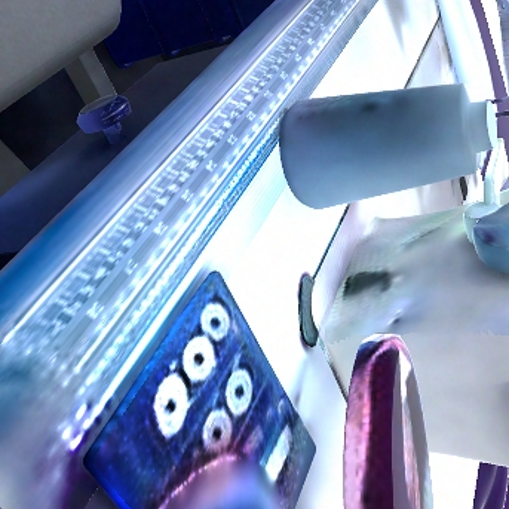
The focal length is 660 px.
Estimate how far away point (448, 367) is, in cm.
37.2
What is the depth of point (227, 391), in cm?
29.9
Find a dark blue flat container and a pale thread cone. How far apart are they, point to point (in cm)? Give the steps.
Dark blue flat container: pixel (221, 483), depth ≈ 29.0 cm
Pale thread cone: pixel (328, 137), depth ≈ 35.2 cm
Gap in the image plane ≈ 17.0 cm
Depth gap = 35.2 - 29.0 = 6.2 cm
Total distance = √(gap in the image plane² + depth gap²) = √(17.0² + 6.2²) = 18.1 cm
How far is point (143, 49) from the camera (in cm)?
123.8
